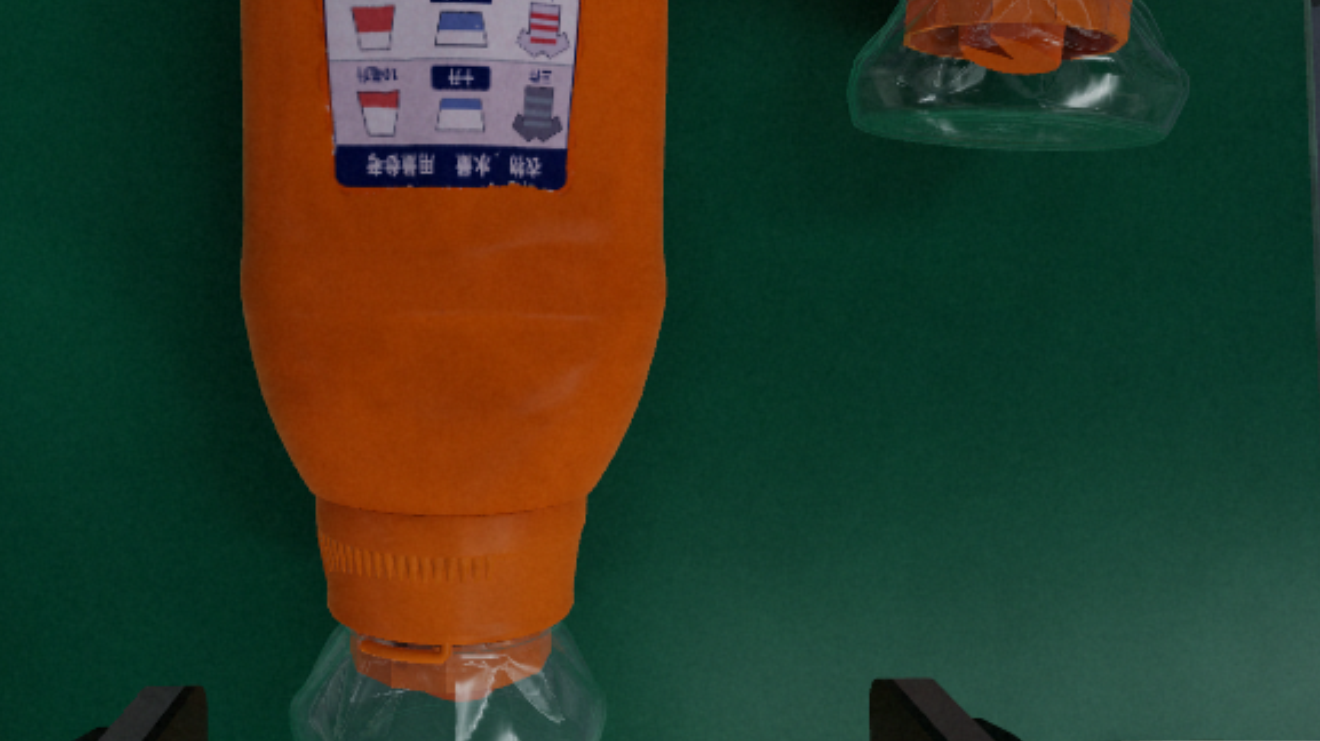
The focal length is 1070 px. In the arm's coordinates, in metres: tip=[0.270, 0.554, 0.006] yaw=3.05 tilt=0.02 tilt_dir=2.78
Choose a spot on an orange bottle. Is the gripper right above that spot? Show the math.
Orange bottle: at (490, 216)
Going straight down, the gripper lands at: (525, 597)
Gap right in the picture ~ -0.005 m
Gap up in the picture ~ 0.072 m
Picture right, in the arm's axes = (cos(yaw), sin(yaw)) = (cos(3.05), sin(3.05)) = (-0.996, 0.091)
Picture up, in the arm's axes = (-sin(yaw), cos(yaw)) = (-0.091, -0.996)
Move = gap right * picture right + gap up * picture up = -0.005 * (-0.996, 0.091) + 0.072 * (-0.091, -0.996) = (-0.002, -0.072) m
New position = tip + move = (0.270, 0.554) + (-0.002, -0.072) = (0.268, 0.482) m
Length of the move = sqrt((-0.002)**2 + (-0.072)**2) = 0.072 m
Lined up (within 0.02 m)? 0.072 >= 0.02, so no
